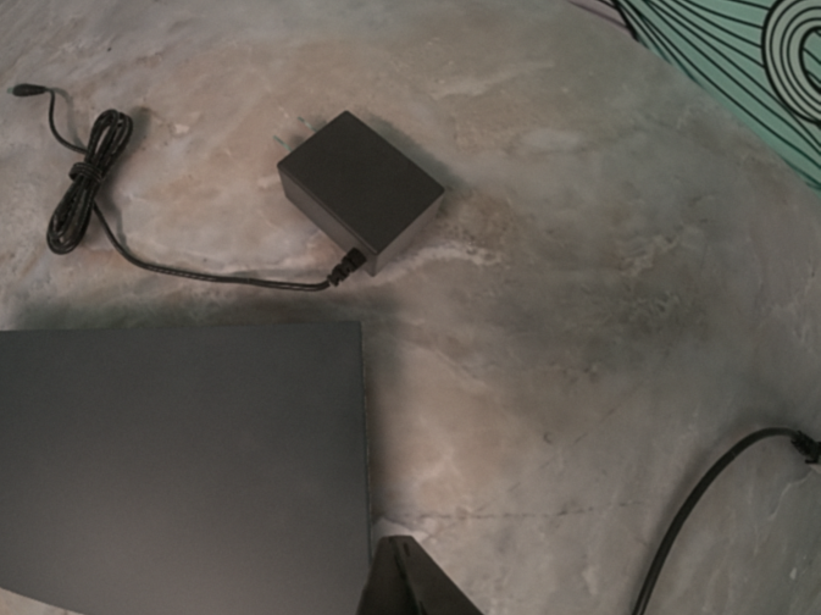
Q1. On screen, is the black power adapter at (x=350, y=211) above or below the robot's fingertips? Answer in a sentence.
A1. The black power adapter at (x=350, y=211) appears above the robot's fingertips in the image.

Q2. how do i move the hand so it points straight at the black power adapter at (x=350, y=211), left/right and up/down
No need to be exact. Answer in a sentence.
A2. Shift it 1 centimetre left and 7 centimetres up.

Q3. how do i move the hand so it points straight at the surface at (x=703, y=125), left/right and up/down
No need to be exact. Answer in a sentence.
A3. Shift it 20 centimetres right and 13 centimetres up.

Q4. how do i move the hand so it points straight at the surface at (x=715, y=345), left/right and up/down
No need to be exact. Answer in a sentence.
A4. Shift it 16 centimetres right and 1 centimetre up.

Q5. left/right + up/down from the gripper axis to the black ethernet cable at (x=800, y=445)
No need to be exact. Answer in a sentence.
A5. The alignment correction needed for the black ethernet cable at (x=800, y=445) in the gripper's own frame is 23 centimetres right and 4 centimetres down.

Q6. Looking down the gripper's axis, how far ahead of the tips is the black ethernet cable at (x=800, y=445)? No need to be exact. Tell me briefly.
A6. Something like 6 centimetres.

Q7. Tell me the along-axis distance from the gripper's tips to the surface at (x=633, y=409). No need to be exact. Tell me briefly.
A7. Approx. 8 centimetres.

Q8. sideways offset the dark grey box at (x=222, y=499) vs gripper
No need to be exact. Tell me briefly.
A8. For the dark grey box: 5 centimetres left.

